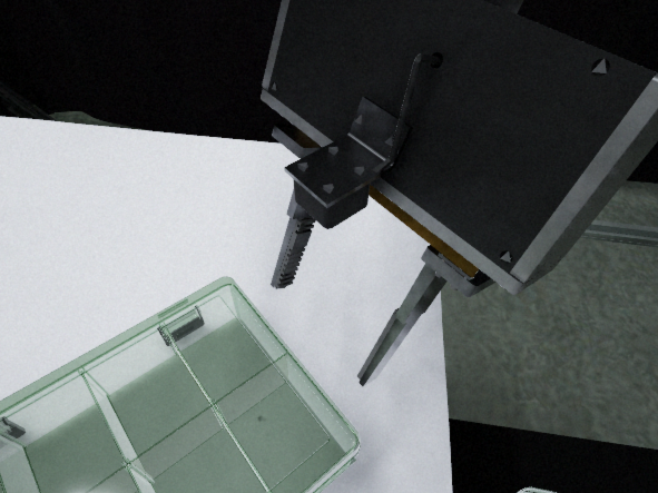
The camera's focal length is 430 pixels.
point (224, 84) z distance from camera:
115.3 centimetres
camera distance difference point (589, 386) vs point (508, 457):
40.2 centimetres
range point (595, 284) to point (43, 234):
120.9 centimetres
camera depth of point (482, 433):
55.3 centimetres
